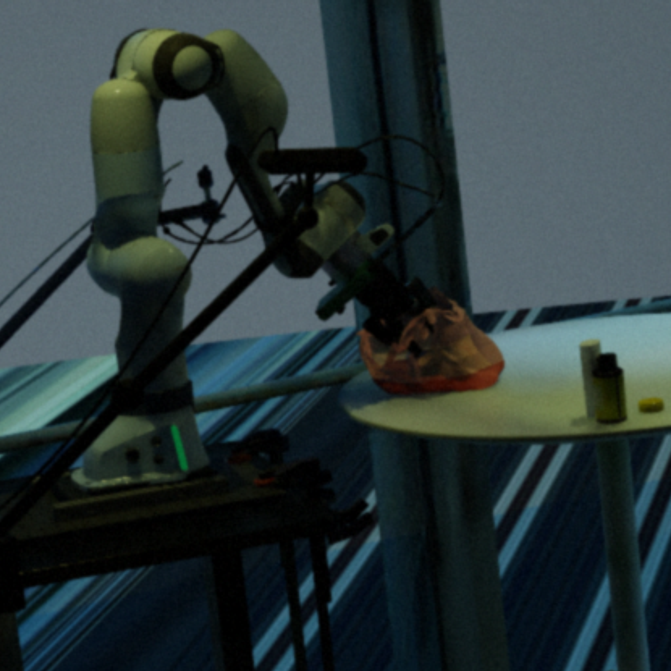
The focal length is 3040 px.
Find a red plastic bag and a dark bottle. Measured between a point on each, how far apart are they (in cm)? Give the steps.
Red plastic bag: at (458, 340), depth ≈ 507.3 cm
Dark bottle: at (610, 372), depth ≈ 471.8 cm
Difference in the image plane ≈ 21.9 cm
Depth difference = 507.3 − 471.8 = 35.5 cm
Straight-line distance = √(difference in the image plane² + depth difference²) = √(21.9² + 35.5²) = 41.7 cm
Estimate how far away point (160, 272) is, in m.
4.755
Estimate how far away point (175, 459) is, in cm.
488.7
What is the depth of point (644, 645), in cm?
523.1
